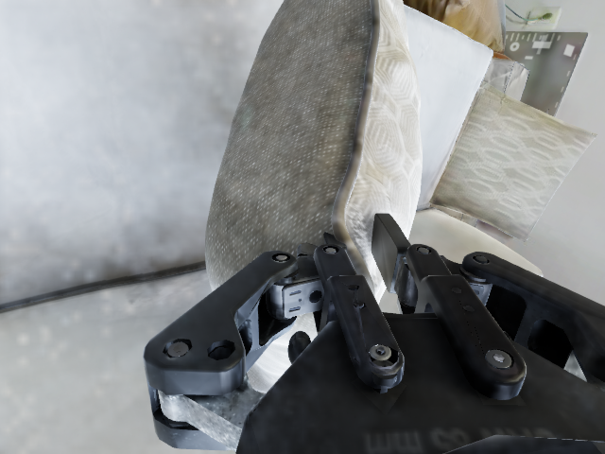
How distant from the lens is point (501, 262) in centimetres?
12.2

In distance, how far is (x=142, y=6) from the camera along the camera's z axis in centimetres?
48.3

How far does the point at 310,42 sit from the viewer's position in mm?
263

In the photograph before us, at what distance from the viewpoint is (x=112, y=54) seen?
48.1 cm

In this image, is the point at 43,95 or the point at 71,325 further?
the point at 71,325

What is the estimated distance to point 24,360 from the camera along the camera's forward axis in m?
0.461

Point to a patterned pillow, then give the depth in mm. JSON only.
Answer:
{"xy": [510, 169], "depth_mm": 1264}

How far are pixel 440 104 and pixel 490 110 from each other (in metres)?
0.247

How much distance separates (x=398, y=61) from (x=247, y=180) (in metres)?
0.126

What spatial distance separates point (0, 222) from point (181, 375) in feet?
1.780

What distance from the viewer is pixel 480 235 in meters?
1.359

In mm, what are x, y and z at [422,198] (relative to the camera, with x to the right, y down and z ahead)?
(480, -116, 1433)

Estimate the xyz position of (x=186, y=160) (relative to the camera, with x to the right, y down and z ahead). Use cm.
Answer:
(-20.1, -11.6, 62.1)

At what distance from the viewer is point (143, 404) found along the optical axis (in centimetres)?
47.9

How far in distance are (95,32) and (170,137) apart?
170 mm

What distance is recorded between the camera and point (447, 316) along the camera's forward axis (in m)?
0.091

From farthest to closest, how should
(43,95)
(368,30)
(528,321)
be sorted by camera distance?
1. (43,95)
2. (368,30)
3. (528,321)

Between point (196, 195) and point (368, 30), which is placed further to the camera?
point (196, 195)
